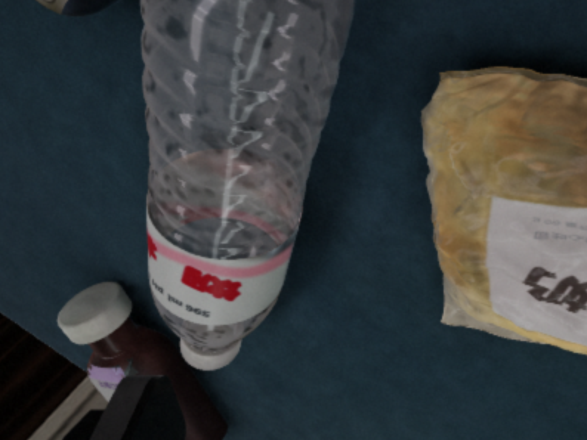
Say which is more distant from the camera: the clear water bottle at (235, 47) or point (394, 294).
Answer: point (394, 294)
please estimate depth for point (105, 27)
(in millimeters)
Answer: about 238 mm
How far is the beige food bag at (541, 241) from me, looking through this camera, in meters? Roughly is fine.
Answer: about 0.14 m
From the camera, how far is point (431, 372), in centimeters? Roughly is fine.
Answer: about 29 cm
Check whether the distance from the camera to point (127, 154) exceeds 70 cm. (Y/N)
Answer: N
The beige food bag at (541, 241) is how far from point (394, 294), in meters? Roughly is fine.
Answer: about 0.12 m
